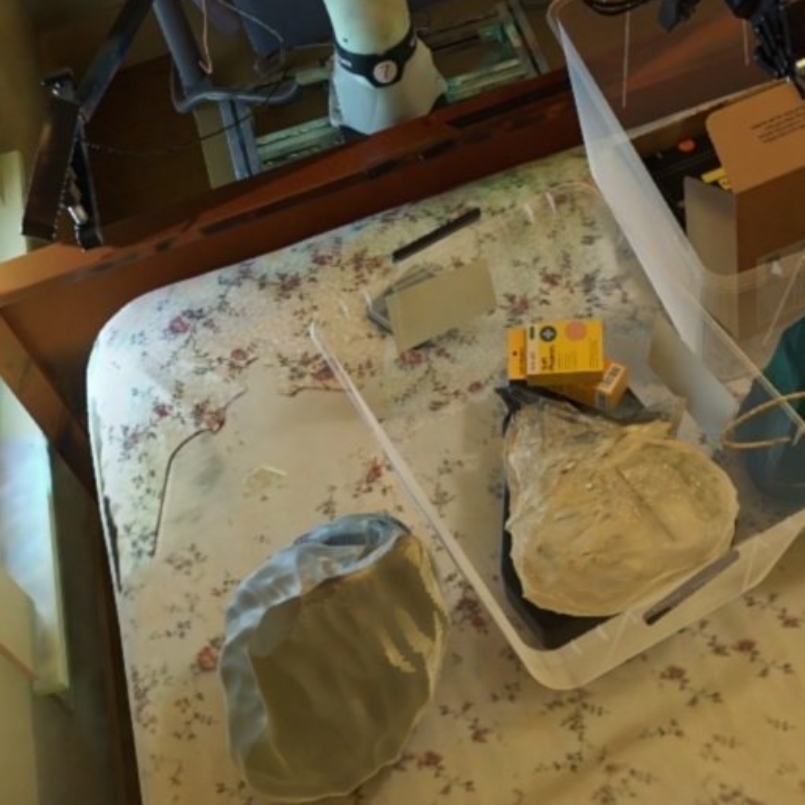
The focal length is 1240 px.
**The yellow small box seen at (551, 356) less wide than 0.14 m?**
Yep.

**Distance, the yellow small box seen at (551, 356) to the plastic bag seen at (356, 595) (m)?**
roughly 0.52 m

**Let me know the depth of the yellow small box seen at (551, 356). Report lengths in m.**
Roughly 1.51 m.

